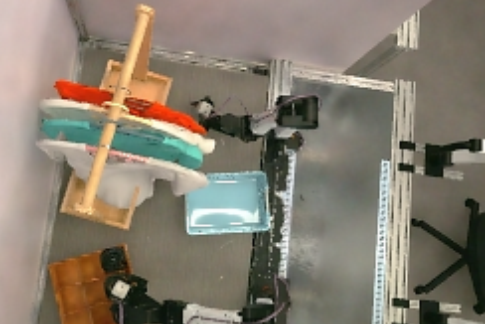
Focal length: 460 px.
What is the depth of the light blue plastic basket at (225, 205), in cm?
167.4
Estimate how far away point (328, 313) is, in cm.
169.4
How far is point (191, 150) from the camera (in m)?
1.322
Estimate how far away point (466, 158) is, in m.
1.689
